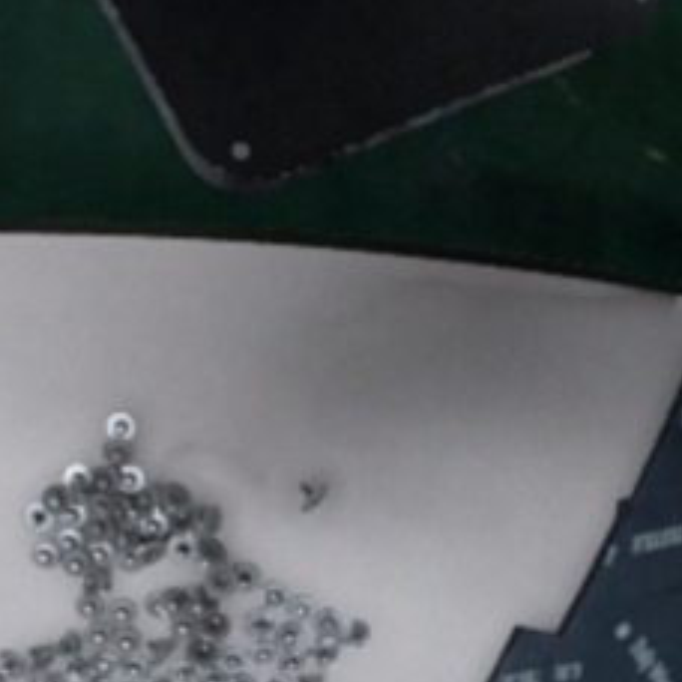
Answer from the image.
Q: Measure the straight-line distance from the spot at (632, 10) to the spot at (70, 510). (Unit: centimeters) Format: JSON
A: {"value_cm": 65.5}
Q: If I'm looking through this camera, how far away is the spot at (459, 82) (centimeters)? Format: JSON
A: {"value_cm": 60.1}
Q: Check whether the distance from the camera to the spot at (94, 629) is below 10 centimeters. Format: JSON
A: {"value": false}
